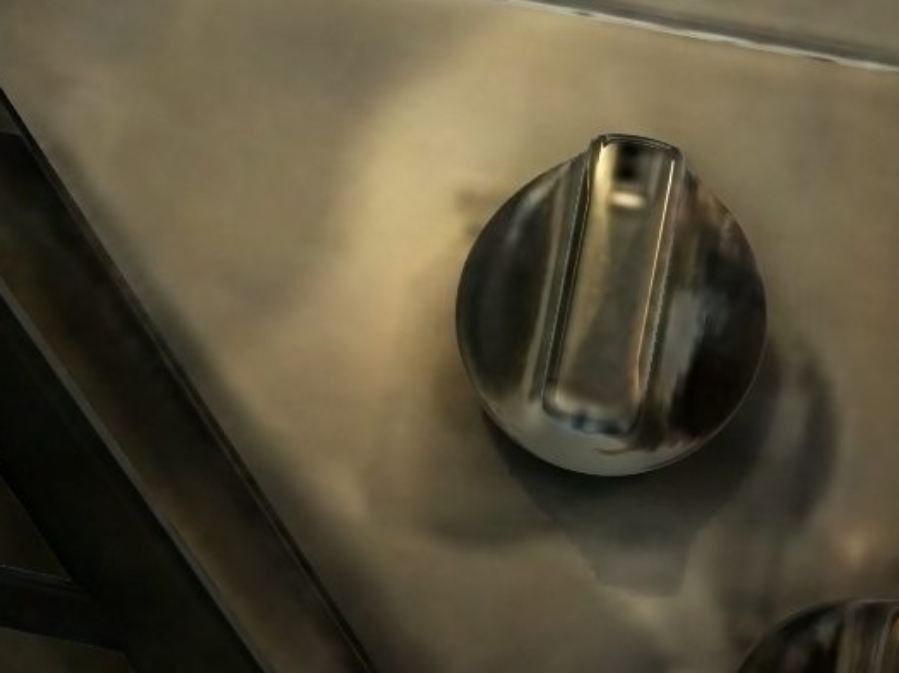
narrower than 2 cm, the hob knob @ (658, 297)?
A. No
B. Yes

A

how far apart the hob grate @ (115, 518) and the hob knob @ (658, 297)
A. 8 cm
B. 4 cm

A

